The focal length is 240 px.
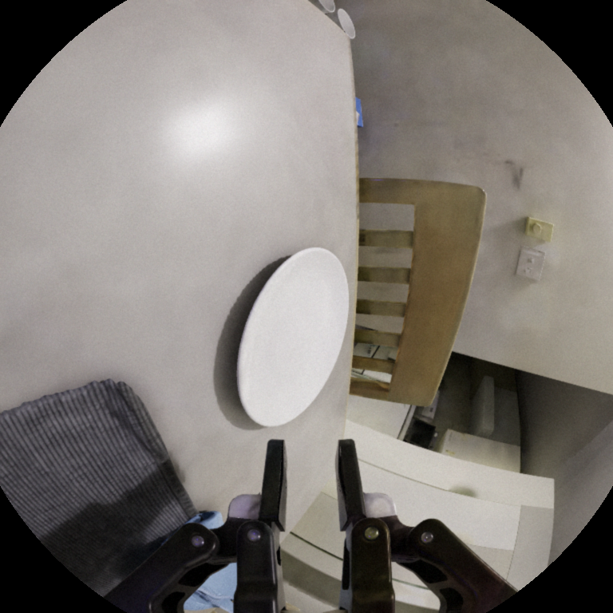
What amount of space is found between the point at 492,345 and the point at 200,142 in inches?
49.58

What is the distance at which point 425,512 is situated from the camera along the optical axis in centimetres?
109.0

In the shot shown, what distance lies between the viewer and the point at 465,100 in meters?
0.565

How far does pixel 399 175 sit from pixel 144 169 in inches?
41.39

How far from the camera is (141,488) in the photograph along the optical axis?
84 millimetres

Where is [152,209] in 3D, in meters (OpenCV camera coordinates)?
(-0.060, -0.038, 0.078)

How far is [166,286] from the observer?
3.64 inches

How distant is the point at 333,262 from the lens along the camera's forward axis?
0.188 m

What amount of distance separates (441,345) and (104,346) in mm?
437

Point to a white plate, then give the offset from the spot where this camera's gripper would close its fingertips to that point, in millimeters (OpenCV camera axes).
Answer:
(280,373), offset (-22, -15, 80)

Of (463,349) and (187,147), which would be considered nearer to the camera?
(187,147)

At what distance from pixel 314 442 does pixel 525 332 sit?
43.04 inches

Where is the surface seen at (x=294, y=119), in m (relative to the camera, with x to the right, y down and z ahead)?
(-0.008, -0.122, 0.127)

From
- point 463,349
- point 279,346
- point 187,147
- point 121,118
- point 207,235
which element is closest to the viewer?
point 121,118

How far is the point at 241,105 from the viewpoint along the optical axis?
0.305 feet

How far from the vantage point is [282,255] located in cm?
15.5

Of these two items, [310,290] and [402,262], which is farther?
[402,262]

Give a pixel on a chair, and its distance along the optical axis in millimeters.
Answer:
(460,222), 262 millimeters

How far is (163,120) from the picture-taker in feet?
0.217
